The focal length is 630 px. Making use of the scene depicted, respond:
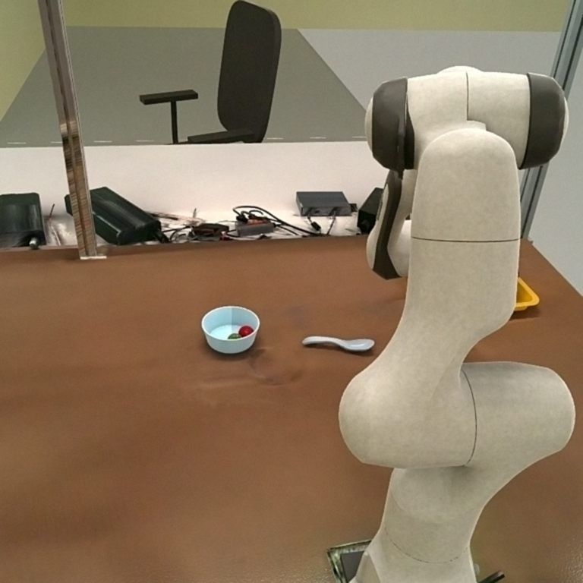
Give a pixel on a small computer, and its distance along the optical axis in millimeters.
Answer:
(304, 204), 1855 millimeters

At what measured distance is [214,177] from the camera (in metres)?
2.068

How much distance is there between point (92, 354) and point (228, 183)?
913 millimetres

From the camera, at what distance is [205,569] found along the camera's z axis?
0.899 metres

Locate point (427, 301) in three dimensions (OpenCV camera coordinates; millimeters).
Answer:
(137, 10, 633)

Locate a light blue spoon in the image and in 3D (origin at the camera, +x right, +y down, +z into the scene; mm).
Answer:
(351, 347), at (126, 118, 1330)

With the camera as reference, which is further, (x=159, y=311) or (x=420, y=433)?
(x=159, y=311)

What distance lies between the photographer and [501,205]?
1.980ft

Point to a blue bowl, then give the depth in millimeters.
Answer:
(222, 319), 1363 millimeters

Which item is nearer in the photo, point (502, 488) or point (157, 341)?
point (502, 488)

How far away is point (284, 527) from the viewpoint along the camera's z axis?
96.3 cm

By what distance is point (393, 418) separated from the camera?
631 millimetres

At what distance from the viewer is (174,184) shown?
2.005m

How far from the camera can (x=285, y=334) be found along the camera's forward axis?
1.364 meters

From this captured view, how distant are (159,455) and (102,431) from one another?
0.120 meters

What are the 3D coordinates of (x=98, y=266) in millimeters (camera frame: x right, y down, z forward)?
(-477, -61, 1556)

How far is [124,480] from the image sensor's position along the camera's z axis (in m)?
1.023

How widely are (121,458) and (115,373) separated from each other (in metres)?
0.220

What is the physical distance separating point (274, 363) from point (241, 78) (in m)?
1.833

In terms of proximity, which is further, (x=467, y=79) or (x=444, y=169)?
(x=467, y=79)
